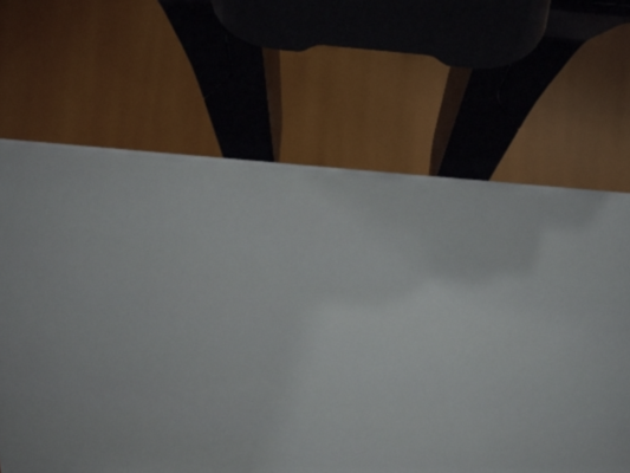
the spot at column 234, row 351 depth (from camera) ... 0.408 metres.
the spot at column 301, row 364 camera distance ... 0.408 metres.
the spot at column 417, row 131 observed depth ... 1.345 metres.
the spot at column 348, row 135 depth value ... 1.343 metres.
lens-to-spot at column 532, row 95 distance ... 0.476 metres.
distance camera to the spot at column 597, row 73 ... 1.355 metres.
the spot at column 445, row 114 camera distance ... 0.498 metres.
